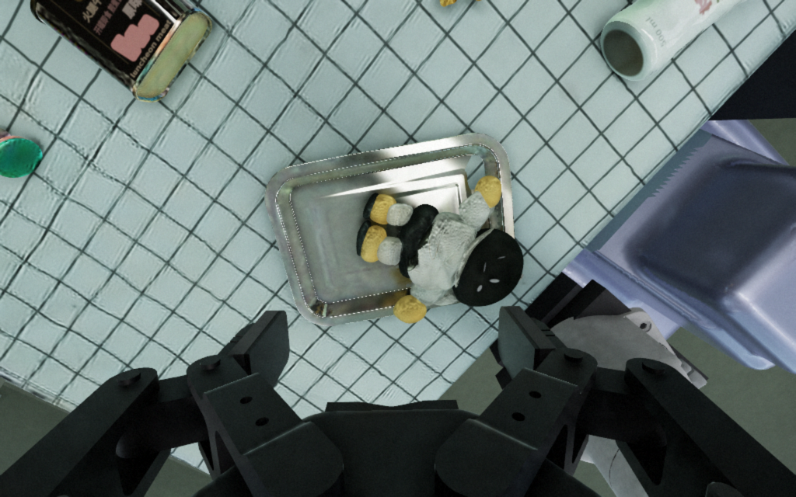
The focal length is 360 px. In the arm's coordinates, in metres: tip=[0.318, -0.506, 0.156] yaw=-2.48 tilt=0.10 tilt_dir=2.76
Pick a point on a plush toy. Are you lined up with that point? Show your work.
Plush toy: pixel (459, 265)
Going straight down, the gripper lands at: (383, 214)
Gap right in the picture ≈ 0.071 m
Gap up in the picture ≈ -0.045 m
Picture right, in the arm's axes = (cos(yaw), sin(yaw)) = (cos(-2.48), sin(-2.48)) = (-0.789, -0.614)
Picture up, in the arm's axes = (-sin(yaw), cos(yaw)) = (0.614, -0.789)
Move = gap right × picture right + gap up × picture up = 0.071 × (-0.789, -0.614) + (-0.045) × (0.614, -0.789) = (-0.084, -0.008) m
New position = tip + move = (0.318, -0.506) + (-0.084, -0.008) = (0.234, -0.514) m
Distance to move = √((-0.084)² + (-0.008)²) = 0.084 m
Lined up (within 0.02 m)? 0.084 ≥ 0.02, so no
